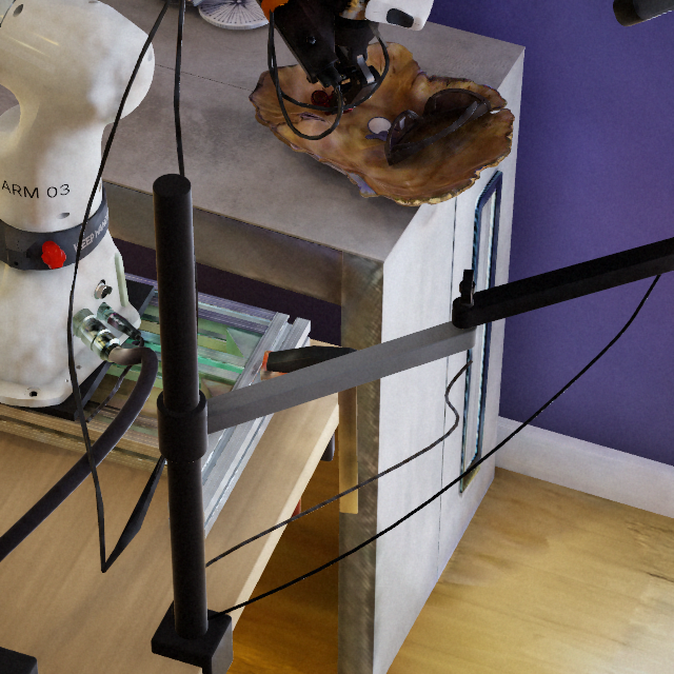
The distance between the lens and the sunglasses at pixel (x=436, y=105) is 279cm.
The distance from the sunglasses at pixel (x=436, y=105) to the point at (x=233, y=155) is 24cm.
distance from the point at (x=361, y=75) to the point at (x=601, y=81) is roughly 42cm
The camera depth at the point at (x=25, y=452) is 239cm.
